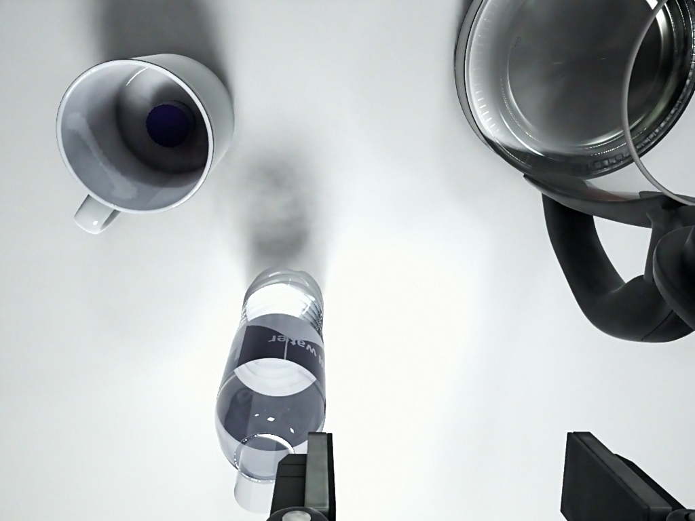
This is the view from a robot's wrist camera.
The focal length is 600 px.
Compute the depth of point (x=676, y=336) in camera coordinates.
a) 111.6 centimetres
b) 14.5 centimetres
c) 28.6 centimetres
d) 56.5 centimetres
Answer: c) 28.6 centimetres
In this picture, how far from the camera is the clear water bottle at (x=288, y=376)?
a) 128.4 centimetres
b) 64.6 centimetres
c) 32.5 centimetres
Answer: c) 32.5 centimetres
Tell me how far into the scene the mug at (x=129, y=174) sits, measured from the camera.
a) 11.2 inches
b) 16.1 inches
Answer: b) 16.1 inches
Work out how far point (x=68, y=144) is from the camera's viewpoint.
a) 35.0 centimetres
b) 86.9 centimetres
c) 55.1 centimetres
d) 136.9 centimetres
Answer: a) 35.0 centimetres
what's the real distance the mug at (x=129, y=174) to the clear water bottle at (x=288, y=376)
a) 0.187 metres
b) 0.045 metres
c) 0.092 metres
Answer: a) 0.187 metres
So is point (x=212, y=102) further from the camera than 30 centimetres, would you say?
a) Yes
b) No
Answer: a) Yes
